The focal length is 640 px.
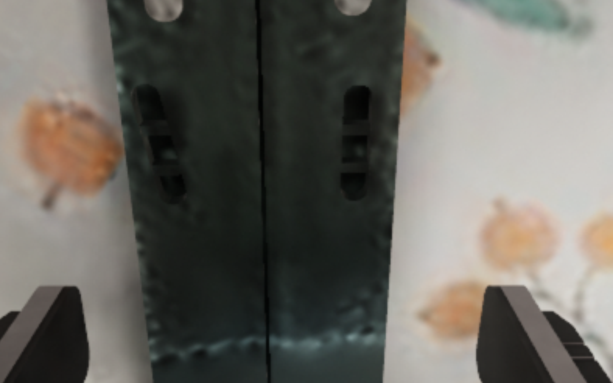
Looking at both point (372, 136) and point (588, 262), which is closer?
point (372, 136)

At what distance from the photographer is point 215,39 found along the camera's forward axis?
0.135 metres

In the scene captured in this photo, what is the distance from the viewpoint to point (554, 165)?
16.7cm

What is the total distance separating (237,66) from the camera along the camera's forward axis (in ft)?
0.452

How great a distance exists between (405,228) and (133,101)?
0.077 metres

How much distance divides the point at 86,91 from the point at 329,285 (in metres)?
0.076

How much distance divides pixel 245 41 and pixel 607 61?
0.088m

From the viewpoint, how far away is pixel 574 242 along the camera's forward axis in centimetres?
17.6

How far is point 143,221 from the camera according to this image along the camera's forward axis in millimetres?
151

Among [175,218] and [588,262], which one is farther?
[588,262]

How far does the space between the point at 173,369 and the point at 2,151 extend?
71mm

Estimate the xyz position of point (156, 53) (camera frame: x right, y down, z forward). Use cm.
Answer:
(-3.2, -2.9, 13.6)

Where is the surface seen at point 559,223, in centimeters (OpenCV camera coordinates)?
(6.8, 0.9, 17.3)

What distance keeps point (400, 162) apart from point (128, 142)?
0.222ft

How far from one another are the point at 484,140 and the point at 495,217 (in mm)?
22

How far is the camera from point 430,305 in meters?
0.182

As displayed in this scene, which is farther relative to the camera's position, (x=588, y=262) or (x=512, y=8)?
(x=588, y=262)

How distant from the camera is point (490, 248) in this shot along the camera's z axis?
17.5cm

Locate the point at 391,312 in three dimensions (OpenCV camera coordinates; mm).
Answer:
(24, 34, 182)

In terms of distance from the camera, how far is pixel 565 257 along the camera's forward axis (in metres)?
0.178

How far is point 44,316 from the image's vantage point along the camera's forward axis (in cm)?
11.5
